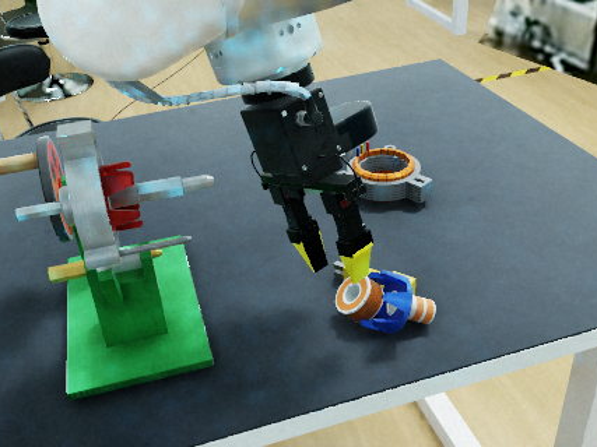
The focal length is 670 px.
Relative to the camera, the point at <336, 428> sits at a depth of 59 inches.
In the comparison between the point at <453, 356> and the housing at pixel <99, 243>, the closer to the camera is the housing at pixel <99, 243>.
Between the hollow cylinder at pixel <361, 303> and the point at <23, 143>, the one lying at greater depth is the point at <23, 143>.
The stator at pixel <375, 168> has a depth from the camera of 36 inches.
As the crow flies, the stator at pixel <375, 168> to the point at <582, 354> is 14 inches.
